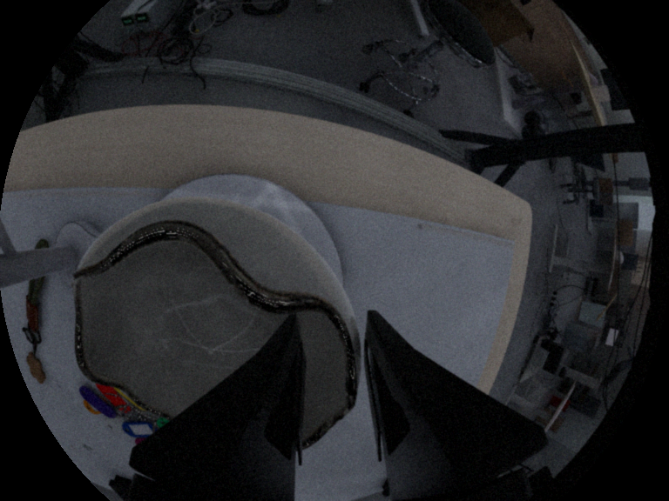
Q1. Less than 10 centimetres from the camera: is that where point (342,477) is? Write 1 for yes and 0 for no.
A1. 0

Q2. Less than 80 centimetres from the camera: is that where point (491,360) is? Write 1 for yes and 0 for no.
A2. 1

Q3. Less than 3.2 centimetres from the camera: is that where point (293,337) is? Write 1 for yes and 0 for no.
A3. 0

